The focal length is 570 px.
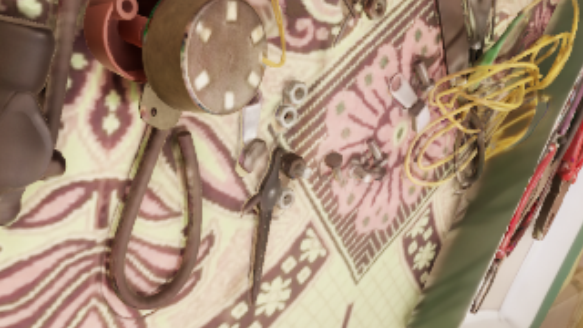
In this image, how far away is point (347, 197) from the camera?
0.397m

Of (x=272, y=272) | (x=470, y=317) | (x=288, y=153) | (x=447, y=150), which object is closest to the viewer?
(x=288, y=153)

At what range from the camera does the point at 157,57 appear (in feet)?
0.755

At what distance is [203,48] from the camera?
22.9 cm

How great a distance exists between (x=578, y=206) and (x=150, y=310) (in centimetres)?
53.9

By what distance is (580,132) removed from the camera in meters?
0.590

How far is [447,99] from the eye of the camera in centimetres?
43.6

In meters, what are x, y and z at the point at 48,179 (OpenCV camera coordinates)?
(-0.099, 0.007, 0.240)

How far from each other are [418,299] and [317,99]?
259 mm

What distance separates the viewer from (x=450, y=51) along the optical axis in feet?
1.336

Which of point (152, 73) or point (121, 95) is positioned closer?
point (152, 73)

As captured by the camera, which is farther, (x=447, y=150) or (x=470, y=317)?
(x=470, y=317)

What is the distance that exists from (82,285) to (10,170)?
8.6 cm

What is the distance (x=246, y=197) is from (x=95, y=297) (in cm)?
9.9

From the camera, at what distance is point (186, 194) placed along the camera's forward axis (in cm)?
30.5

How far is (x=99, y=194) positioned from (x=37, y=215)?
0.028 metres

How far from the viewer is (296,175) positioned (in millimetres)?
337

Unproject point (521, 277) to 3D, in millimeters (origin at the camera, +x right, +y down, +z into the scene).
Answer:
(281, 139, 666)

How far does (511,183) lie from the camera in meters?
0.473

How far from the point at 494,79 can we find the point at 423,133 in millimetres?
92

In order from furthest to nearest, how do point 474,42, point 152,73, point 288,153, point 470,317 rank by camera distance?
1. point 470,317
2. point 474,42
3. point 288,153
4. point 152,73

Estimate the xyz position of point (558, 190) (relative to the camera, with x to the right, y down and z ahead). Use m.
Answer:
(0.293, 0.029, 0.606)

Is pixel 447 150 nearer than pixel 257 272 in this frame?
No
